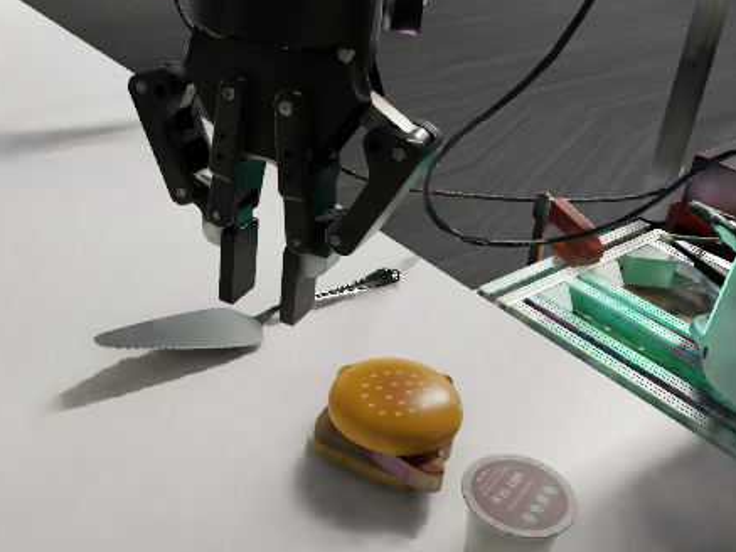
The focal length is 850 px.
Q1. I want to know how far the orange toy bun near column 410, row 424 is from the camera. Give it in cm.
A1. 42.2 centimetres

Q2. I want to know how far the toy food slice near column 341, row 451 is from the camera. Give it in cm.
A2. 44.0 centimetres

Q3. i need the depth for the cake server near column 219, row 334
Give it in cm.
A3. 52.0 centimetres

